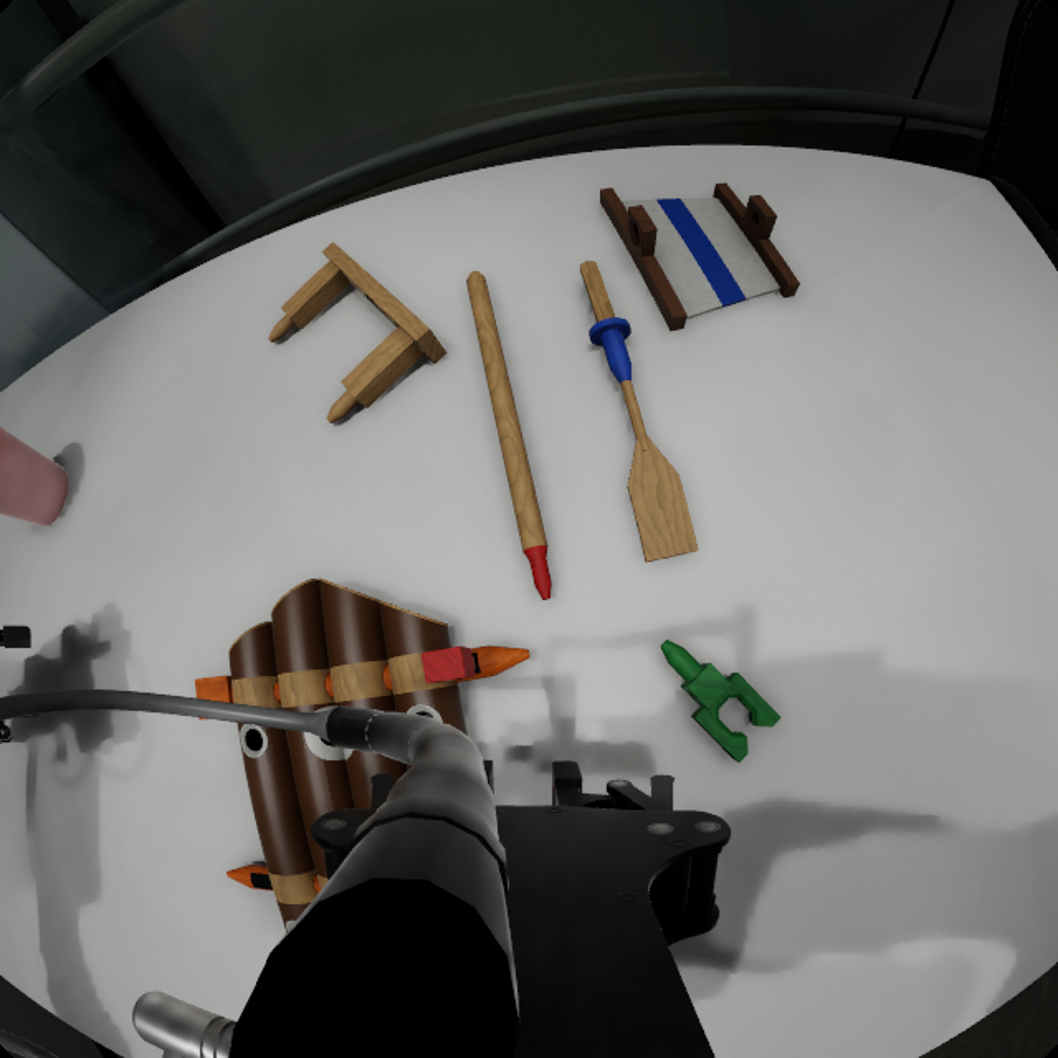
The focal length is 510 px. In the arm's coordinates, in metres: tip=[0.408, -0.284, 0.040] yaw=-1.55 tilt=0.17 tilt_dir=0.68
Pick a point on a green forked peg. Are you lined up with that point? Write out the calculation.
Green forked peg: at (708, 716)
Spot straight below the gripper: (538, 752)
Offset right in the image ≈ 0.076 m
Offset up in the image ≈ 0.015 m
Image right, in the arm's axes = (cos(yaw), sin(yaw)) = (cos(-1.55), sin(-1.55)) = (0.021, -1.000)
Image up, in the arm's axes = (-sin(yaw), cos(yaw)) = (1.000, 0.021)
Move = offset right · image right + offset up · image up = 0.076 · (0.021, -1.000) + 0.015 · (1.000, 0.021) = (0.017, -0.076) m
New position = tip + move = (0.408, -0.284) + (0.017, -0.076) = (0.425, -0.360) m
Distance to move = √(0.017² + (-0.076)²) = 0.078 m
Lined up (within 0.02 m)? 0.078 ≥ 0.02, so no
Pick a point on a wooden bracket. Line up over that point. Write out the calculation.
Wooden bracket: at (399, 357)
Spot straight below the gripper: (538, 752)
Offset right in the image ≈ -0.074 m
Offset up in the image ≈ 0.200 m
Image right, in the arm's axes = (cos(yaw), sin(yaw)) = (cos(-1.55), sin(-1.55)) = (0.021, -1.000)
Image up, in the arm's axes = (-sin(yaw), cos(yaw)) = (1.000, 0.021)
Move = offset right · image right + offset up · image up = -0.074 · (0.021, -1.000) + 0.200 · (1.000, 0.021) = (0.198, 0.078) m
New position = tip + move = (0.408, -0.284) + (0.198, 0.078) = (0.606, -0.206) m
Distance to move = √(0.198² + 0.078²) = 0.213 m
Lined up before the move (within 0.02 m)? 0.213 ≥ 0.02, so no
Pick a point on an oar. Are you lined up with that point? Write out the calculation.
Oar: at (671, 528)
Spot straight below the gripper: (538, 752)
Offset right in the image ≈ 0.064 m
Offset up in the image ≈ 0.103 m
Image right, in the arm's axes = (cos(yaw), sin(yaw)) = (cos(-1.55), sin(-1.55)) = (0.021, -1.000)
Image up, in the arm's axes = (-sin(yaw), cos(yaw)) = (1.000, 0.021)
Move = offset right · image right + offset up · image up = 0.064 · (0.021, -1.000) + 0.103 · (1.000, 0.021) = (0.104, -0.062) m
New position = tip + move = (0.408, -0.284) + (0.104, -0.062) = (0.512, -0.346) m
Distance to move = √(0.104² + (-0.062)²) = 0.121 m
Lined up (within 0.02 m)? 0.121 ≥ 0.02, so no
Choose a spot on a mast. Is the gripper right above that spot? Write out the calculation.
Mast: at (501, 381)
Spot straight below the gripper: (538, 752)
Offset right in the image ≈ -0.017 m
Offset up in the image ≈ 0.182 m
Image right, in the arm's axes = (cos(yaw), sin(yaw)) = (cos(-1.55), sin(-1.55)) = (0.021, -1.000)
Image up, in the arm's axes = (-sin(yaw), cos(yaw)) = (1.000, 0.021)
Move = offset right · image right + offset up · image up = -0.017 · (0.021, -1.000) + 0.182 · (1.000, 0.021) = (0.182, 0.021) m
New position = tip + move = (0.408, -0.284) + (0.182, 0.021) = (0.590, -0.263) m
Distance to move = √(0.182² + 0.021²) = 0.183 m
Lined up (within 0.02 m)? 0.183 ≥ 0.02, so no
